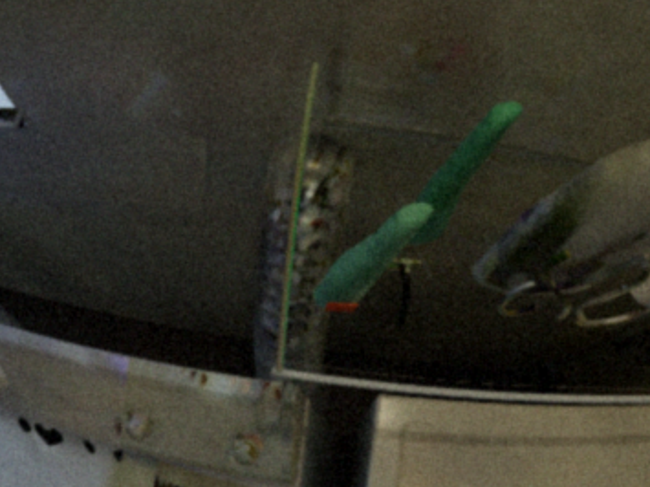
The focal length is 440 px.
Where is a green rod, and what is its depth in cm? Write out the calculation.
Location: (376, 257)
Opposite edges: (355, 246), (384, 269)
Size in pixels = √((384 − 355)² + (269 − 246)²) = 37 px
True size ≈ 2.9 cm
Depth = focal length × true size / size in pixels = 440 × 2.9 / 37 = 34.5 cm
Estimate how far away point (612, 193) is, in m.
0.277
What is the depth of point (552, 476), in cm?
62.0
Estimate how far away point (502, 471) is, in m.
0.623
